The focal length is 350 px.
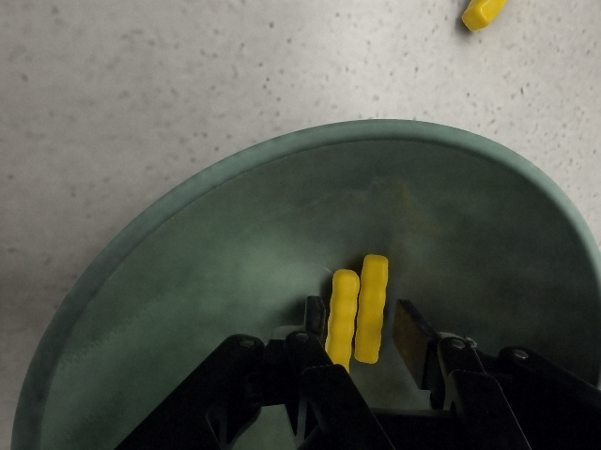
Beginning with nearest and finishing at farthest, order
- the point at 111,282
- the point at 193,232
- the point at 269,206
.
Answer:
the point at 111,282, the point at 193,232, the point at 269,206

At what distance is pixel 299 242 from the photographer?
0.159 metres

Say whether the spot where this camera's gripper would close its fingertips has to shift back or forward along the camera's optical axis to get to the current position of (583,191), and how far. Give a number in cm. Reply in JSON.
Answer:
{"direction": "forward", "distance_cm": 3.9}

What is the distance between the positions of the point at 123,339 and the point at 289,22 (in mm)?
136

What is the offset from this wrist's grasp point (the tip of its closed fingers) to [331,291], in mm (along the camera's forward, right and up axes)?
(4, -11, 10)

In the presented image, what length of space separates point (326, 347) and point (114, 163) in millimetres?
125

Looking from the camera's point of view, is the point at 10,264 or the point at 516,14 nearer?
the point at 10,264

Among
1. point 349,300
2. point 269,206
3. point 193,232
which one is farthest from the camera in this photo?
point 349,300

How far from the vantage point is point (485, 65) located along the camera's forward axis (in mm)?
173

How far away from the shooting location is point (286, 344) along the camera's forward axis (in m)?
0.116

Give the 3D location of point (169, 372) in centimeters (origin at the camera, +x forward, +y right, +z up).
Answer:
(13.6, -5.1, -5.8)

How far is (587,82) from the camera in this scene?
0.190m

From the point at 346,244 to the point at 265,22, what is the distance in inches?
4.01

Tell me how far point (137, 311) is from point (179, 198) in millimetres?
60

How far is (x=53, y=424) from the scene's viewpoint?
0.259 ft

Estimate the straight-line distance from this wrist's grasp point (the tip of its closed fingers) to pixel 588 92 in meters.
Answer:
0.176

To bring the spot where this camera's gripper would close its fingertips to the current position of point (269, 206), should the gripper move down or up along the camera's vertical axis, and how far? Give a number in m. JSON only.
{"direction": "up", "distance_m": 0.049}

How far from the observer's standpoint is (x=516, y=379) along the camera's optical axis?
0.112m

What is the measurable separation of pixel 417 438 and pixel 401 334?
74 mm

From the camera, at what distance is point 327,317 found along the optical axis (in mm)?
175

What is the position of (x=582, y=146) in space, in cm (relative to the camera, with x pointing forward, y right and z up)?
(19.9, 16.1, 4.5)

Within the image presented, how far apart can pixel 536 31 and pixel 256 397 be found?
0.211 metres

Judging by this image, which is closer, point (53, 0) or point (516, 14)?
point (53, 0)

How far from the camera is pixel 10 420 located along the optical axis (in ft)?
0.510

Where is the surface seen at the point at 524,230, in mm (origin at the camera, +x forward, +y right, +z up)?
(109, 70, -2)

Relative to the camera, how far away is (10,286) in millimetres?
143

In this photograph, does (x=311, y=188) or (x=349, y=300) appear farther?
(x=349, y=300)
